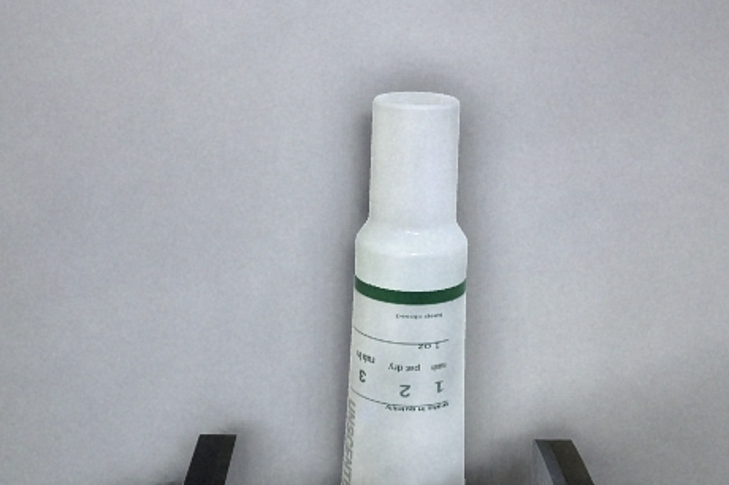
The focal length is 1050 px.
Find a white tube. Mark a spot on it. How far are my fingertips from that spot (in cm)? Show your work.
Where the fingertips would meet: pixel (385, 475), depth ~ 21.1 cm
White tube: pixel (398, 363), depth ~ 20.0 cm
Ahead = object depth - fingertip depth = 20.0 - 21.1 = -1.1 cm
Right of the fingertips ~ 0.2 cm
Down from the fingertips ~ -2.4 cm
Distance = sqrt(ahead**2 + right**2 + down**2) = sqrt((-1.1)**2 + 0.2**2 + (-2.4)**2) = 2.6 cm
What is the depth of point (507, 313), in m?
0.221
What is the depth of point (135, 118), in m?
0.213
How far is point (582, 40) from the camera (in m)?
0.210
